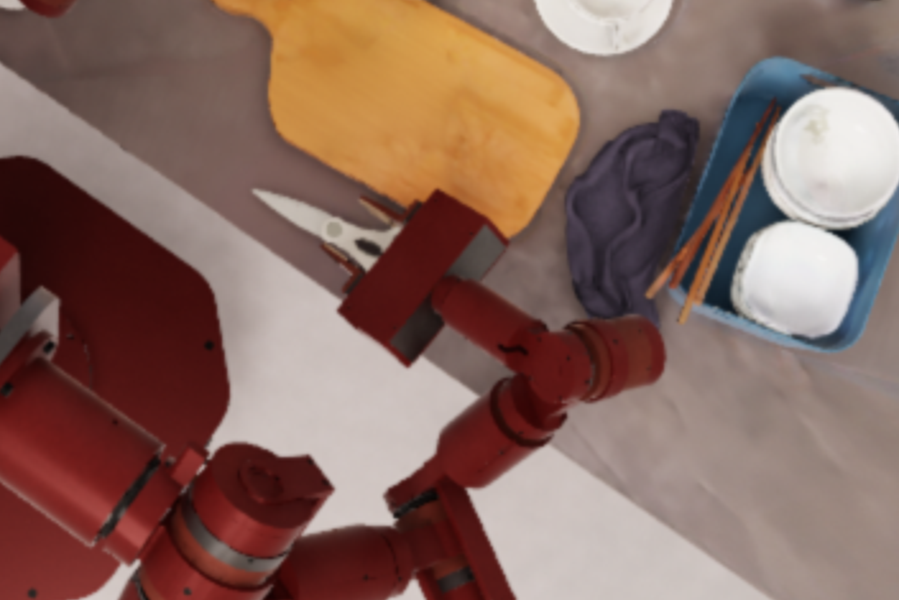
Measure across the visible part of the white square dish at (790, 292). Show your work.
True span ≈ 9.6 cm
Edge pixels: (748, 262), (852, 296)
Span in pixels = sqrt((852 - 748)^2 + (296 - 262)^2) = 109 px
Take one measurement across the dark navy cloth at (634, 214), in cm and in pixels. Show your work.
True span ≈ 10.7 cm
Edge pixels: (564, 200), (676, 223)
Span in pixels = sqrt((676 - 564)^2 + (223 - 200)^2) = 114 px
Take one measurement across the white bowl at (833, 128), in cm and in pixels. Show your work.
True span ≈ 11.5 cm
Edge pixels: (838, 87), (838, 216)
Span in pixels = 216 - 87 = 129 px
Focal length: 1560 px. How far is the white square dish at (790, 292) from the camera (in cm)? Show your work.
Depth = focal length * true span / span in pixels = 1560 * 9.6 / 109 = 137.4 cm
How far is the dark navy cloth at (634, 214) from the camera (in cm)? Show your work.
Depth = focal length * true span / span in pixels = 1560 * 10.7 / 114 = 146.4 cm
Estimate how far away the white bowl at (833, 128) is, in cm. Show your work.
Depth = focal length * true span / span in pixels = 1560 * 11.5 / 129 = 139.1 cm
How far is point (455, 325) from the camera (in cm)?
130.0
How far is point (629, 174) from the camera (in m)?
1.503
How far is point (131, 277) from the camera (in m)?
2.179
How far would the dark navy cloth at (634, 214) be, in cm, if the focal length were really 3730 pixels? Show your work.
Depth = focal length * true span / span in pixels = 3730 * 10.7 / 114 = 350.1 cm
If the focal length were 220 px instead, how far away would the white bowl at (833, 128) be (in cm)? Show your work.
Depth = focal length * true span / span in pixels = 220 * 11.5 / 129 = 19.6 cm
